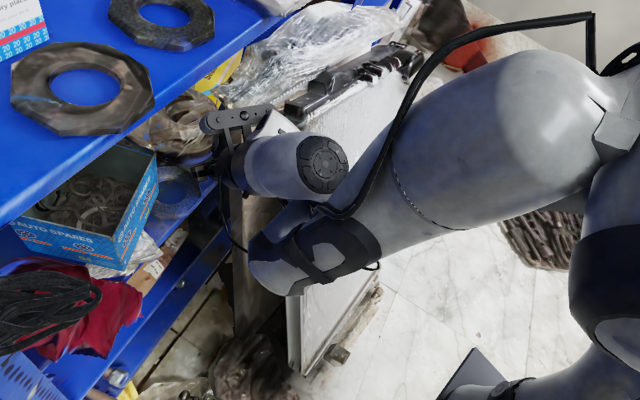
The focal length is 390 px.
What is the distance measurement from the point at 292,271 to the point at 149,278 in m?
0.602

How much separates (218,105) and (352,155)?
36.8 centimetres

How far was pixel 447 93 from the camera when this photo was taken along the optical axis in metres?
0.258

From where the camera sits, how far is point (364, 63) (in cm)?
96.6

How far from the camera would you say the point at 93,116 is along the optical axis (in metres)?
0.328

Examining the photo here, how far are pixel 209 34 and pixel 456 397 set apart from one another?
0.669m

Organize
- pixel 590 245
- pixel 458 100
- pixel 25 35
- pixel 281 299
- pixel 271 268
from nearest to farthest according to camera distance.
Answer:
1. pixel 590 245
2. pixel 458 100
3. pixel 25 35
4. pixel 271 268
5. pixel 281 299

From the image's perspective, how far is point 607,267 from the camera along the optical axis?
0.602 ft

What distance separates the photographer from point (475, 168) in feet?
0.776

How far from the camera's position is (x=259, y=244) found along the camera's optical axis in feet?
1.562

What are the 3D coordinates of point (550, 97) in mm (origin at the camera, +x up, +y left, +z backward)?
(54, -121, -212)

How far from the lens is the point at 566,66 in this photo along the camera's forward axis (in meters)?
0.222

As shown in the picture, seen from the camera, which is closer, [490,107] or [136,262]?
[490,107]

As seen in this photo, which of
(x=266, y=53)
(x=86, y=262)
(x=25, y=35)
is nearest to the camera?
(x=25, y=35)

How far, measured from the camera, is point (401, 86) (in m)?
1.178

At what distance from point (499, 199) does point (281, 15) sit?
1.329 feet

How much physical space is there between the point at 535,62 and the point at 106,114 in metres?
0.327

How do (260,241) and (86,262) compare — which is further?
(86,262)

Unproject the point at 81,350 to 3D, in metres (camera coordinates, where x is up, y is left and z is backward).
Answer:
(-0.214, 0.342, -0.542)

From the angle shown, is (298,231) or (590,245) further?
(298,231)

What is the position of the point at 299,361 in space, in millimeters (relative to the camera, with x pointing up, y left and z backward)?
(-509, 66, -1231)

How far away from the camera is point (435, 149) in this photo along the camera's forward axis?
255mm

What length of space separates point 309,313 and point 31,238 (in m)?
0.770
